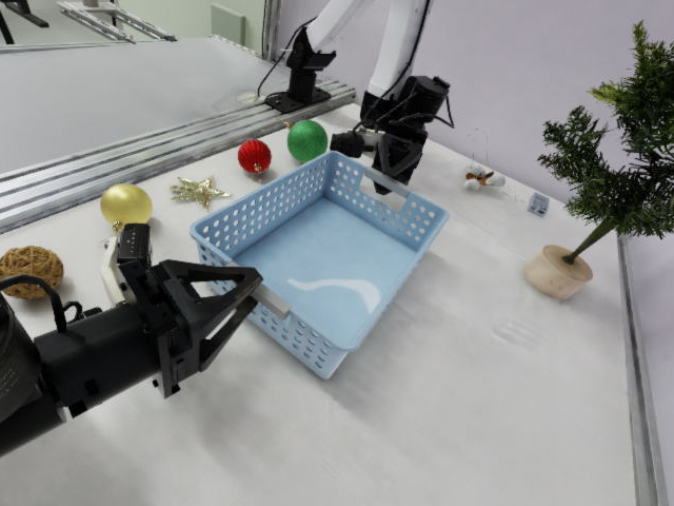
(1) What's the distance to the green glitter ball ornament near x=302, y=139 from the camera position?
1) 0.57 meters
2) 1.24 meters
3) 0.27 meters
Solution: 1) 0.57 meters
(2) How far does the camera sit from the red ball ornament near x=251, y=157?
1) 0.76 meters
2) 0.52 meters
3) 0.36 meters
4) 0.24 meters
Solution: 2) 0.52 meters
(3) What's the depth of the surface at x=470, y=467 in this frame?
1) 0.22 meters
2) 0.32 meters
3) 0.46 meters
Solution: 2) 0.32 meters
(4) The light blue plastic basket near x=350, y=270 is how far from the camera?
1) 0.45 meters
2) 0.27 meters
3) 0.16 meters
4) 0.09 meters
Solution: 1) 0.45 meters
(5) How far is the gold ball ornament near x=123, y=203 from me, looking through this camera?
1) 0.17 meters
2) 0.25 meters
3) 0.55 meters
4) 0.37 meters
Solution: 4) 0.37 meters
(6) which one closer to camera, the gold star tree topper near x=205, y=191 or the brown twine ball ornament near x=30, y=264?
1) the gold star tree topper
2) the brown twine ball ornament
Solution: 2) the brown twine ball ornament
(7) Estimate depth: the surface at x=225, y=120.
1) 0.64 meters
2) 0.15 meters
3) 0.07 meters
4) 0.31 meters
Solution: 1) 0.64 meters
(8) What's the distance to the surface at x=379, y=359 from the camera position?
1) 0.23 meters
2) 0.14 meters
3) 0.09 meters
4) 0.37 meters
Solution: 4) 0.37 meters
